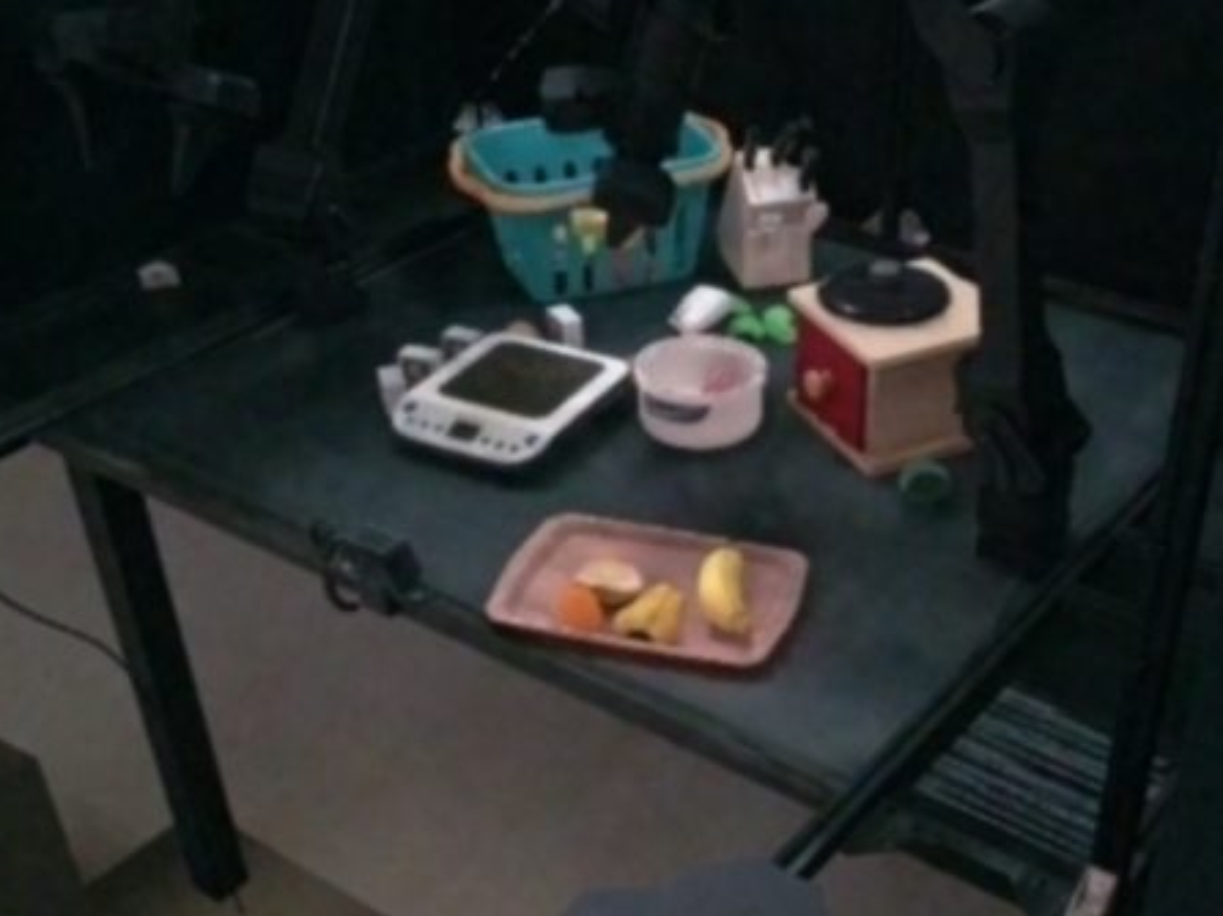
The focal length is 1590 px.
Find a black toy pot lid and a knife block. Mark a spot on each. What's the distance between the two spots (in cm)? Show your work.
Black toy pot lid: at (859, 294), depth ≈ 134.5 cm
Knife block: at (755, 259), depth ≈ 161.2 cm
Difference in the image plane ≈ 13.2 cm
Depth difference = 161.2 − 134.5 = 26.7 cm
Straight-line distance = √(difference in the image plane² + depth difference²) = √(13.2² + 26.7²) = 29.8 cm
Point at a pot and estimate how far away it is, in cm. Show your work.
Position in the image: (728, 412)
Edges: (638, 392), (762, 392)
Size in pixels = 762 − 638 = 124 px
Physical size ≈ 10.7 cm
Depth = focal length × physical size / size in pixels = 1590 × 10.7 / 124 = 137.2 cm
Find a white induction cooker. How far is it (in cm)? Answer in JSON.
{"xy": [464, 412], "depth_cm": 136.6}
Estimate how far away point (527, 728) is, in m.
2.26
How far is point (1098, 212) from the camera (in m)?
1.57
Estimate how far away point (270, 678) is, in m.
2.34
